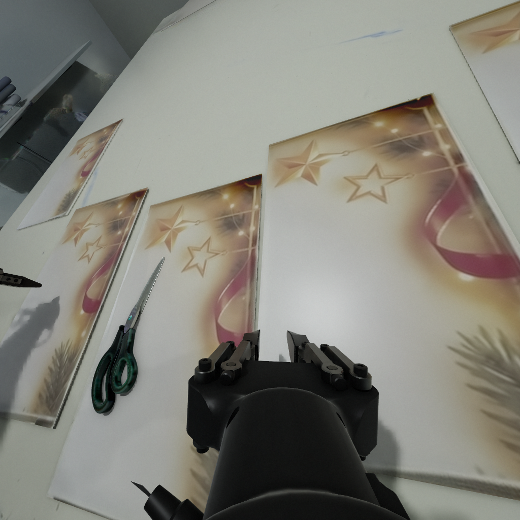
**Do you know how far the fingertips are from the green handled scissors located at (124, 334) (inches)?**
10.3 inches

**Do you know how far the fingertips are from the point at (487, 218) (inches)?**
10.6 inches

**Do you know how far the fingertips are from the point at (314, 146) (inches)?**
13.5 inches

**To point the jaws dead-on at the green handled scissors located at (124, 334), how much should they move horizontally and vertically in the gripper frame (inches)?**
9.0 inches to the left; 1.6 inches down

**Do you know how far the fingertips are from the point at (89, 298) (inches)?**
16.2 inches

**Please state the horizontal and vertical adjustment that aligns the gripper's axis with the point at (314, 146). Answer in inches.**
3.2 inches to the right; 11.1 inches up

